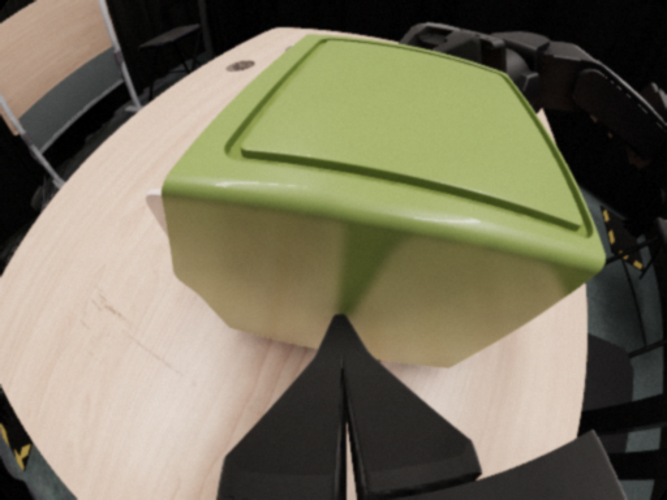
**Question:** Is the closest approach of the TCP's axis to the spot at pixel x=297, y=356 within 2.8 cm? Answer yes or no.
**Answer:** No

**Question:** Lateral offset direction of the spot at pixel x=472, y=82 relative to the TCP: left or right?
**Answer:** Right

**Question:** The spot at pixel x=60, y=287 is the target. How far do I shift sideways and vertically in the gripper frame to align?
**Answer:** 25.7 cm to the left, 3.5 cm down

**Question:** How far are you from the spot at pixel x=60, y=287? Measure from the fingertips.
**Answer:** ~26.7 cm

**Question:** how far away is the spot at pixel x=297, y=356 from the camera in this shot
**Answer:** ~16.4 cm

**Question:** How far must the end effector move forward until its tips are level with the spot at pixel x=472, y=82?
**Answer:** ~4.4 cm

